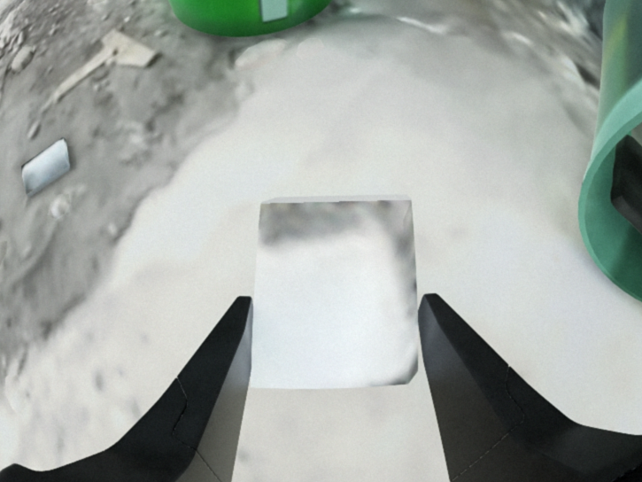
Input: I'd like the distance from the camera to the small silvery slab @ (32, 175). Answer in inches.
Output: 8.6 inches
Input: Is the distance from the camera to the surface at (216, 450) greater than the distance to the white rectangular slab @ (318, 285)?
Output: nope
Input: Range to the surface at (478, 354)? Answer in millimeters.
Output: 79 millimeters
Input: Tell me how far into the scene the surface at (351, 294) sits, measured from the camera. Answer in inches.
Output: 3.9 inches
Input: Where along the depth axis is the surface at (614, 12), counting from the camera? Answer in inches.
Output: 5.9 inches
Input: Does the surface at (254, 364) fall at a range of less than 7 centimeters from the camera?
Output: nope
